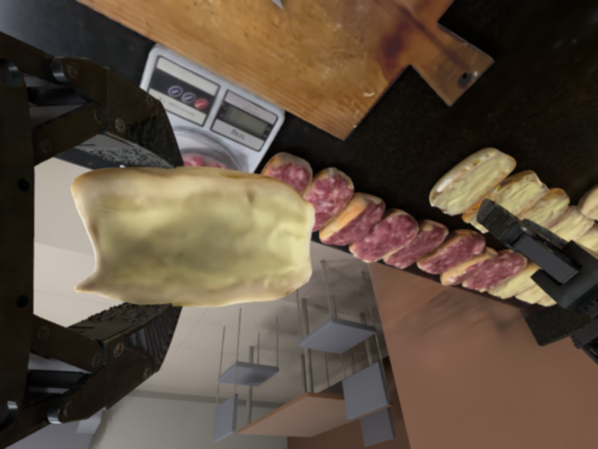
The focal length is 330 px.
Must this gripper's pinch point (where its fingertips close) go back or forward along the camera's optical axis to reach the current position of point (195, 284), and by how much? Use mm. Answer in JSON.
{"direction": "back", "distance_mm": 32}

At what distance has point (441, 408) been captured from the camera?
1.02 m

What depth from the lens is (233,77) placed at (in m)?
0.36

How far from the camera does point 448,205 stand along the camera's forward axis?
1.759ft

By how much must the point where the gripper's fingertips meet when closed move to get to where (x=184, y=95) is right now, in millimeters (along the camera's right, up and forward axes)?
(-59, 152, 173)

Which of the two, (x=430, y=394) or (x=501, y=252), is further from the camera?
(x=430, y=394)

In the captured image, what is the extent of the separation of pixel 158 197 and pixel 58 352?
8.6cm

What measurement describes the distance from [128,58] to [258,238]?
1.017 feet

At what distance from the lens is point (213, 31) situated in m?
0.33

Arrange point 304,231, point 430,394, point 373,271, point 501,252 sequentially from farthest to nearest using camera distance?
point 373,271
point 430,394
point 501,252
point 304,231

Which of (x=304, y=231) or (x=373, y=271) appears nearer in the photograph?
(x=304, y=231)

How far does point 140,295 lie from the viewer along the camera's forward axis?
0.16 meters

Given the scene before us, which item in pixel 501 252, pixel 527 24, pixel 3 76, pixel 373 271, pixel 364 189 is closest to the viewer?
pixel 3 76

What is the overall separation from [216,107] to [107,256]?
27.3 cm

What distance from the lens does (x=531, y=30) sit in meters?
0.37

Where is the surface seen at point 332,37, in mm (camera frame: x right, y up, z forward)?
(34, 193, 340)

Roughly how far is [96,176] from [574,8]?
0.48 m

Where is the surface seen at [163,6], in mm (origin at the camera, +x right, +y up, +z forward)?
(-128, 205, 310)

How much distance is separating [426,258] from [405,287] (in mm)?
715

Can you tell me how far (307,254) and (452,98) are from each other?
12.61 inches

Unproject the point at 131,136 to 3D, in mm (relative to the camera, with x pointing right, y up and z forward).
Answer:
(-68, 35, 133)

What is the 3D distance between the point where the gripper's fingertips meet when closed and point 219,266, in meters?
0.04

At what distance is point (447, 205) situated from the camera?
0.54 meters

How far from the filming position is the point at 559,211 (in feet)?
1.83

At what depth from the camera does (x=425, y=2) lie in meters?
0.32

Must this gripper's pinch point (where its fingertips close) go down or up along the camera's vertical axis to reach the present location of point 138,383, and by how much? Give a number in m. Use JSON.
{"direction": "down", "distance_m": 0.059}

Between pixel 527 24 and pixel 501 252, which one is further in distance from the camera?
pixel 501 252
